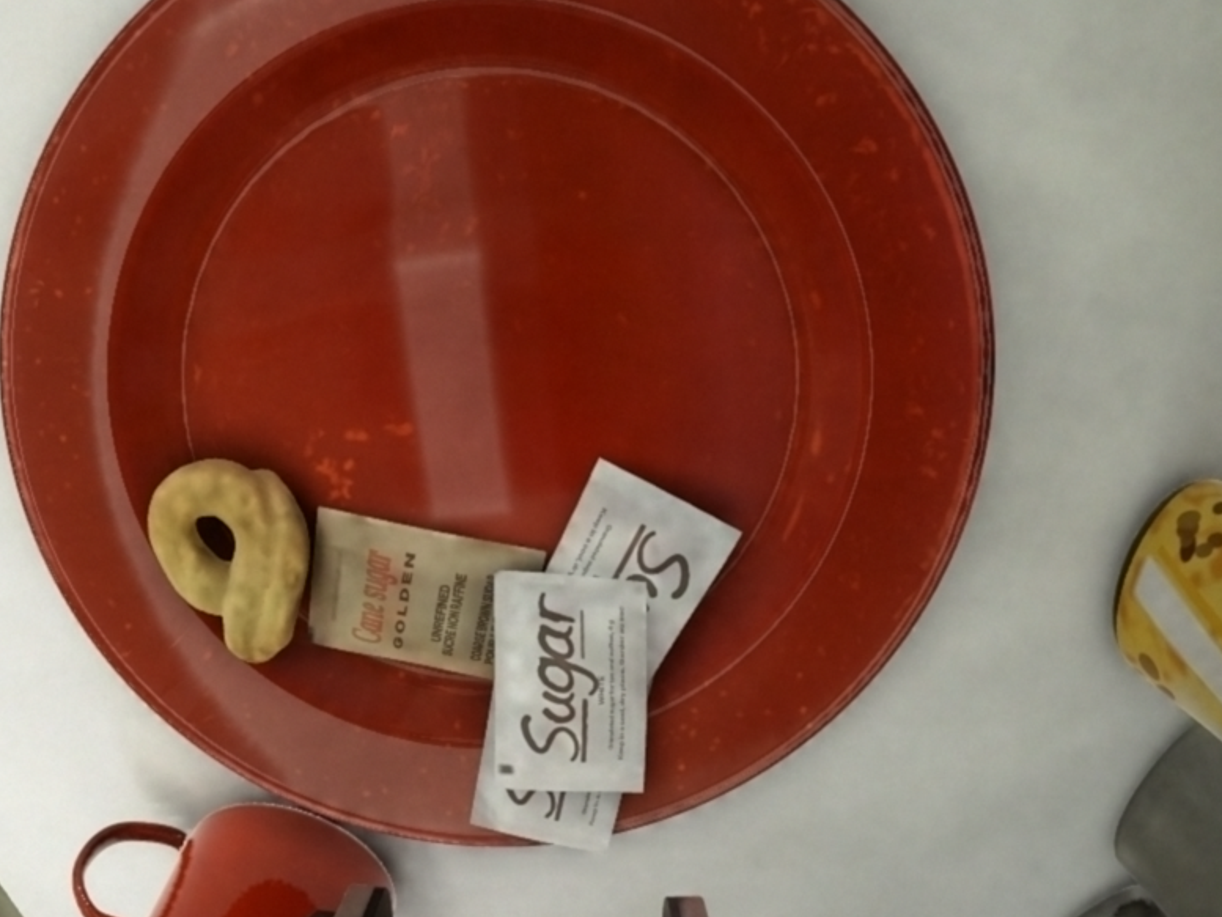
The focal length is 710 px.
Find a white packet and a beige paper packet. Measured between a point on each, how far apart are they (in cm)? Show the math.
White packet: pixel (582, 700), depth: about 18.1 cm
Beige paper packet: pixel (403, 567), depth: about 18.3 cm
Offset in the image plane: about 5.9 cm
Depth offset = 18.3 - 18.1 = 0.2 cm
Total distance = sqrt(offset in the image plane^2 + depth offset^2) = sqrt(5.9^2 + 0.2^2) = 5.9 cm
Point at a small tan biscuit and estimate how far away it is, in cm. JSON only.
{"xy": [250, 582], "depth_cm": 16.3}
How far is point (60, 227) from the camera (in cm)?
13.9
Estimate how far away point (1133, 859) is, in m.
0.225
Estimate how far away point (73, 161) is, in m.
0.134
